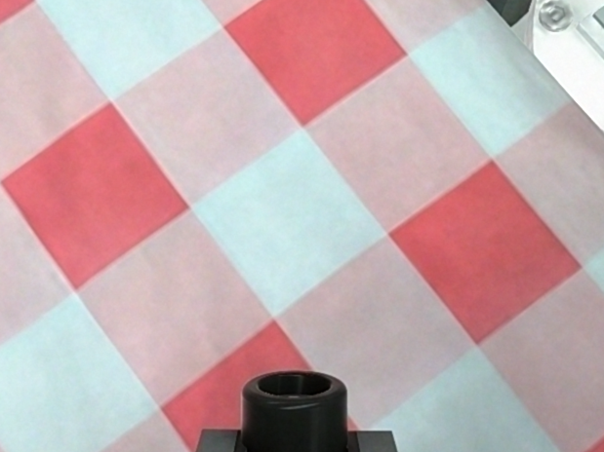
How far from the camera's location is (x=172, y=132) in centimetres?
32.1

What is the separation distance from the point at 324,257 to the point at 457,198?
4.3cm

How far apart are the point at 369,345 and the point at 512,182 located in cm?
6.5

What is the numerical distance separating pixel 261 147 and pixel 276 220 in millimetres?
23

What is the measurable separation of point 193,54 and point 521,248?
11.3 cm

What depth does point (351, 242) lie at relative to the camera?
31.1 centimetres

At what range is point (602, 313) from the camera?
310 mm

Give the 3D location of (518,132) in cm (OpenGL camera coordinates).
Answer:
(6.5, 2.8, -32.4)

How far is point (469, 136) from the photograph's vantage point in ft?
1.059

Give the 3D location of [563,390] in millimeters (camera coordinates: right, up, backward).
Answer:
(73, -46, -303)

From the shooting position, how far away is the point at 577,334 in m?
0.307

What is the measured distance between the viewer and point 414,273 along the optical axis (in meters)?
0.309

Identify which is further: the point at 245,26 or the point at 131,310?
the point at 245,26

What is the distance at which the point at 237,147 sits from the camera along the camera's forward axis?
32.0cm

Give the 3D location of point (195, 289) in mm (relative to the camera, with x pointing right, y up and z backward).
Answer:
(-30, -18, -309)

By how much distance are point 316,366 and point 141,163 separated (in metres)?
0.079

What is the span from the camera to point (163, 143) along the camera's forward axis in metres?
0.320

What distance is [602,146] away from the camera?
0.325m

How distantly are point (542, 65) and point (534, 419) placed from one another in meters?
0.108
